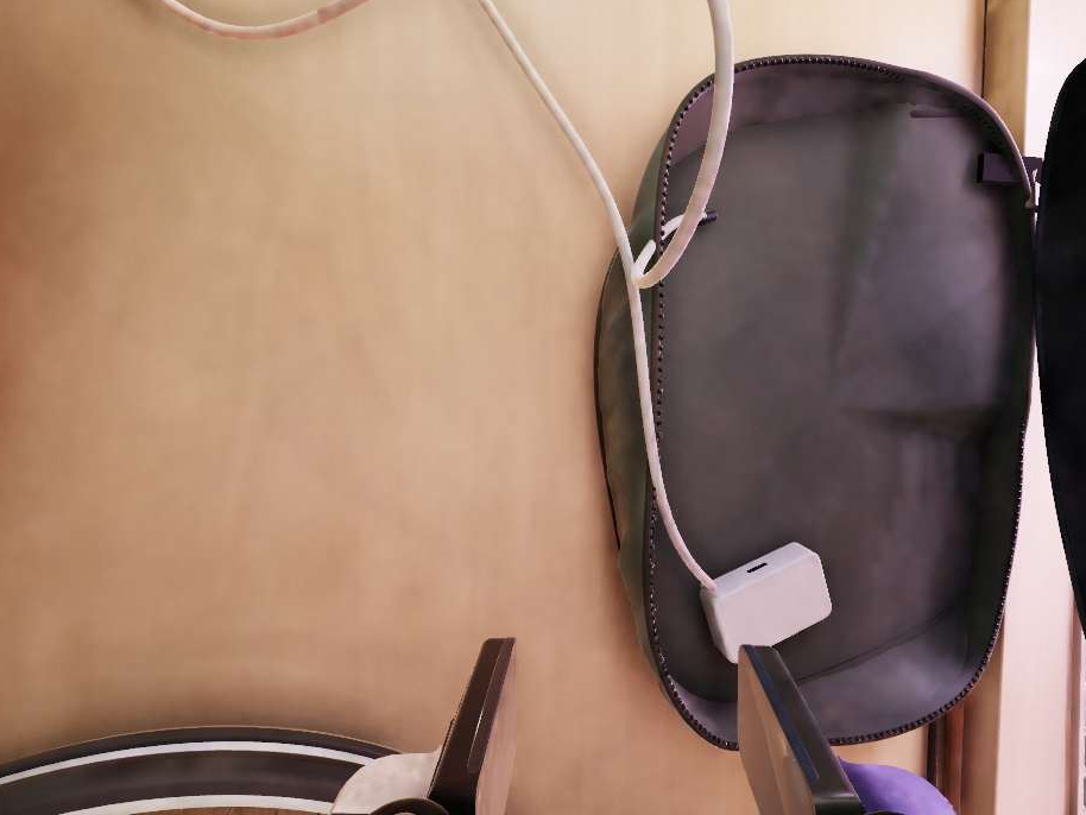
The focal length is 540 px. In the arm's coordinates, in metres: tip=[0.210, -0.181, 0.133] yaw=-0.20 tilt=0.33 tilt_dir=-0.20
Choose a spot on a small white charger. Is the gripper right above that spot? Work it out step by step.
Small white charger: at (761, 587)
Spot straight below the gripper: (534, 544)
Error right in the image ≈ 0.076 m
Error up in the image ≈ -0.018 m
Image right, in the arm's axes = (cos(yaw), sin(yaw)) = (cos(-0.20), sin(-0.20)) = (0.980, -0.199)
Image up, in the arm's axes = (-sin(yaw), cos(yaw)) = (0.199, 0.980)
Move = error right × image right + error up × image up = 0.076 × (0.980, -0.199) + (-0.018) × (0.199, 0.980) = (0.071, -0.033) m
New position = tip + move = (0.210, -0.181) + (0.071, -0.033) = (0.281, -0.214) m
Distance to move = √(0.071² + (-0.033)²) = 0.078 m
Lined up (within 0.02 m)? 0.078 ≥ 0.02, so no
